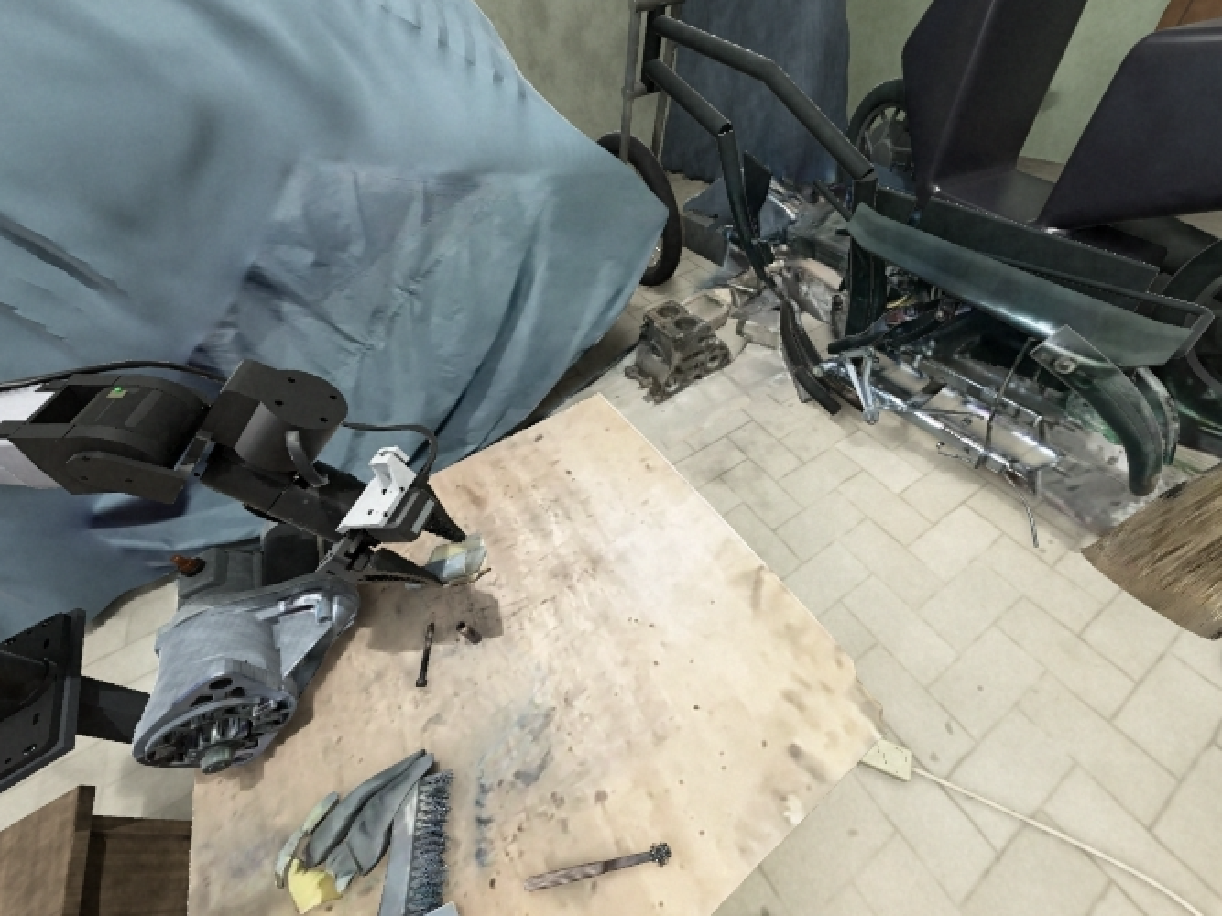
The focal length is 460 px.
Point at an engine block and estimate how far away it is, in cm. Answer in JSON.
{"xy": [671, 347], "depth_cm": 143.3}
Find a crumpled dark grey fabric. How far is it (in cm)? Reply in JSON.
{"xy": [370, 832], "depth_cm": 42.1}
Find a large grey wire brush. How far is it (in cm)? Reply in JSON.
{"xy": [413, 852], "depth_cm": 40.8}
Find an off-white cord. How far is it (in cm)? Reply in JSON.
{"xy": [876, 759], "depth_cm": 80.9}
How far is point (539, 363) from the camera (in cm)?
129.1
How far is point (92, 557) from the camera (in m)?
1.05
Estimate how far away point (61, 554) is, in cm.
100.6
